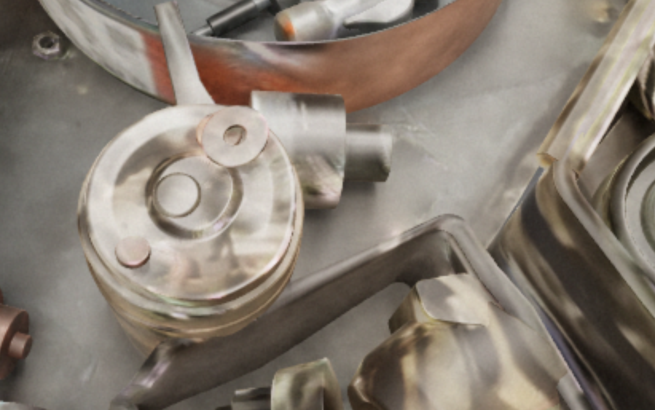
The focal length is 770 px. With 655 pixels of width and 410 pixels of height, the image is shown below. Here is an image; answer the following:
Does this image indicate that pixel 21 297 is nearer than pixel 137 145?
No

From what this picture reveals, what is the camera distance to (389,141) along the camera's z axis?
0.367 m

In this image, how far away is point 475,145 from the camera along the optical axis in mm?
415

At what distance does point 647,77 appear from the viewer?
0.284 m

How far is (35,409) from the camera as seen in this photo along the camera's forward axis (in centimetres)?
30.5

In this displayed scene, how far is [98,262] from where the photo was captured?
0.263 m

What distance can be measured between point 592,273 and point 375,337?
120mm

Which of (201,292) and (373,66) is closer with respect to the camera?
(201,292)

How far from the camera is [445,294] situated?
31.1 centimetres

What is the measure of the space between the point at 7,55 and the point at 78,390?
0.186m

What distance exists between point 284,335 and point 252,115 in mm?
107

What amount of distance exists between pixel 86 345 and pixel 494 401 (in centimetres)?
18.5

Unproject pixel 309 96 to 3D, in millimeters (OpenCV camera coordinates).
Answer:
(-8, -51, 362)

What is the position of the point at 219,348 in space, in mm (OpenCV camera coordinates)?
(-42, 55, 303)

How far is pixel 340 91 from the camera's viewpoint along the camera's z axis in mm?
391

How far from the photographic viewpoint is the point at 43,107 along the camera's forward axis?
1.321 feet

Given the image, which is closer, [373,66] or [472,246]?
[472,246]
